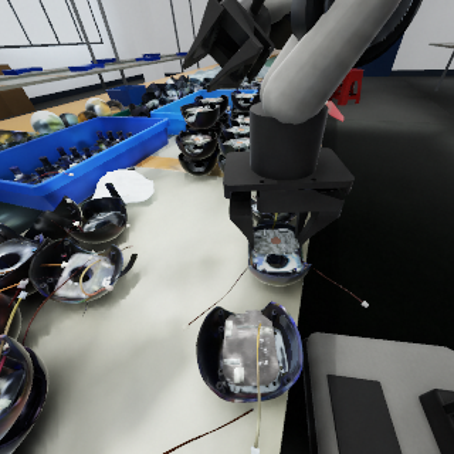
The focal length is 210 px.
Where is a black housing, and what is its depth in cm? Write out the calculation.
Location: (104, 270)
Opposite edges: (78, 303), (84, 249)
Size in the image = √((84 - 78)² + (303 - 249)²) = 54 px
Physical size ≈ 6.9 cm
Depth = focal length × physical size / size in the image = 210 × 6.9 / 54 = 26.8 cm
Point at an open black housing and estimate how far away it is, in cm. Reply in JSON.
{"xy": [109, 213], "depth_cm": 35.6}
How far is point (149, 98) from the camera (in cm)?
87.6
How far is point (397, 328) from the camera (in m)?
0.934
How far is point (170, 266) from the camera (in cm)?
29.2
